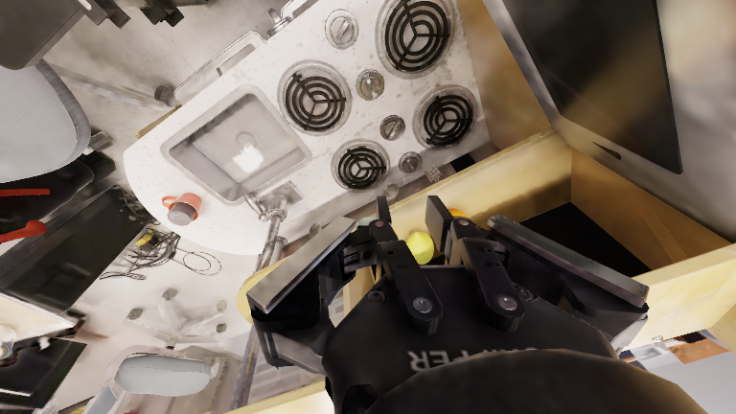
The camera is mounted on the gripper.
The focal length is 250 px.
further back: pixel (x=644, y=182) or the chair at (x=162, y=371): The chair at (x=162, y=371).
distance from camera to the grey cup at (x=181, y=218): 52.1cm.
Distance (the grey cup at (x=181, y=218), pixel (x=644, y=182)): 69.8cm.
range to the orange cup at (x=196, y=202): 54.5cm.
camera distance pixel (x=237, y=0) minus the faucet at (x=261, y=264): 32.1cm.
